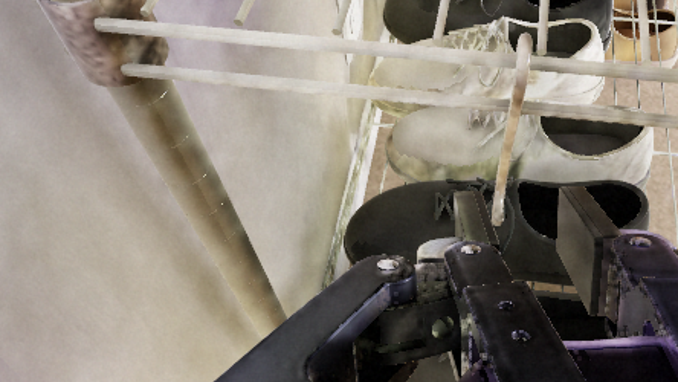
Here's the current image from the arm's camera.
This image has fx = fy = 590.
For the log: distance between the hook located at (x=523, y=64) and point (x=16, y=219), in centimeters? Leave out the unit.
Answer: 18
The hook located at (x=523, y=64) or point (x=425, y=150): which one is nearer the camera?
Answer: hook located at (x=523, y=64)
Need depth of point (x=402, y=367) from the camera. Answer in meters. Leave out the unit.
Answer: 0.13
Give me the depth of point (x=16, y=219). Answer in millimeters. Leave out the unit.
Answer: 227
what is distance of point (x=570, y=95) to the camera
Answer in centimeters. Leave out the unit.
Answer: 67
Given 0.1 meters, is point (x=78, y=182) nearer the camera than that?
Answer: Nope.
